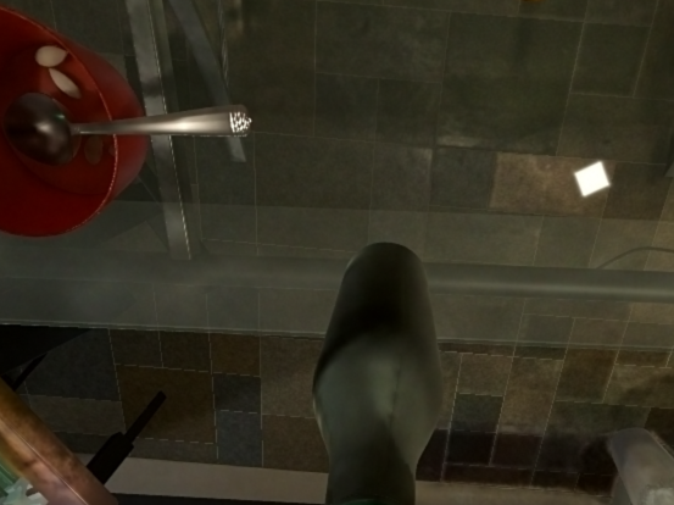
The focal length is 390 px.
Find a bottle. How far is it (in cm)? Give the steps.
Pixel: (357, 383)
Endpoints: (312, 387), (443, 379)
Size in the image = √((443 − 312)² + (387 − 379)²) = 131 px
Real size ≈ 4.6 cm
Distance = focal length × real size / size in the image = 390 × 4.6 / 131 = 13.7 cm
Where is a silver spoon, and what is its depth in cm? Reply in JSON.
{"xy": [34, 137], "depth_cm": 24.8}
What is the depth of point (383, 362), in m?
0.129
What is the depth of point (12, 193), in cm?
24.1
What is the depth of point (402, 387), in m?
0.125
